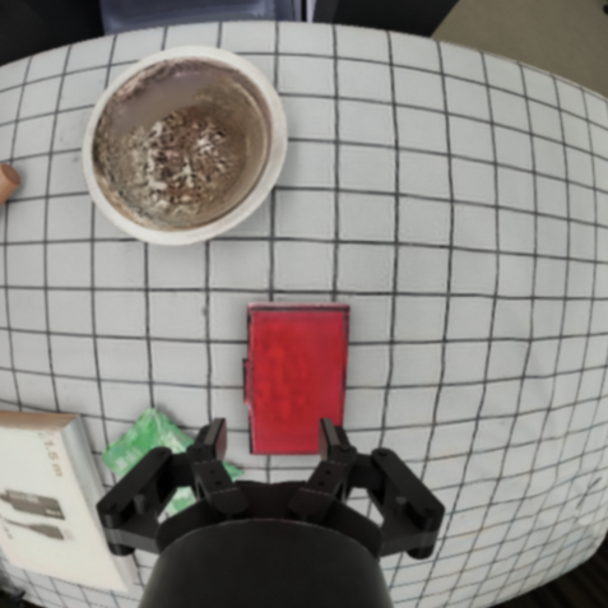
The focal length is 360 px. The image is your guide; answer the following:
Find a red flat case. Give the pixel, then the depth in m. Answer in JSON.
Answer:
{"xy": [288, 383], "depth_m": 0.258}

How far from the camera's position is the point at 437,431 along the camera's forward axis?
11.55 inches

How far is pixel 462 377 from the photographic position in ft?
0.945

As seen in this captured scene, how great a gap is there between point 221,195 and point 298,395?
0.509 feet

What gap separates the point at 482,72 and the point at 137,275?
1.141ft

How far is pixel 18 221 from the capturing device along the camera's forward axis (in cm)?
23.3

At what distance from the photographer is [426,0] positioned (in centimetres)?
29.8

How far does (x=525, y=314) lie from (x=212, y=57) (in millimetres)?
324

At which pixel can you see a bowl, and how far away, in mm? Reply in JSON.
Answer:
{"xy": [151, 89], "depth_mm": 204}

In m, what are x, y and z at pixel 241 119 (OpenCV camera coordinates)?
(-0.043, -0.131, 0.228)

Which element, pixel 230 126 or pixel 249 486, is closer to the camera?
pixel 249 486

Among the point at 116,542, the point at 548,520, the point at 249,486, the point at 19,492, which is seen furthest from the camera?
the point at 548,520

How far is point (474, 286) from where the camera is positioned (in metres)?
0.277

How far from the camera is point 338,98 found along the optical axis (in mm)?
246

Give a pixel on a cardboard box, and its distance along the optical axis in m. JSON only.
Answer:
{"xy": [96, 492], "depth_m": 0.257}

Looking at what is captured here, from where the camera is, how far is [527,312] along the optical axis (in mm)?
286

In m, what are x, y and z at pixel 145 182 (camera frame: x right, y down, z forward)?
(-0.114, -0.088, 0.232)

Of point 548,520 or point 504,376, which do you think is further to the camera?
point 548,520

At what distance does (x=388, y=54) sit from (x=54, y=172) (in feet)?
0.971

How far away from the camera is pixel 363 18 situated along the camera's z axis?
349 mm
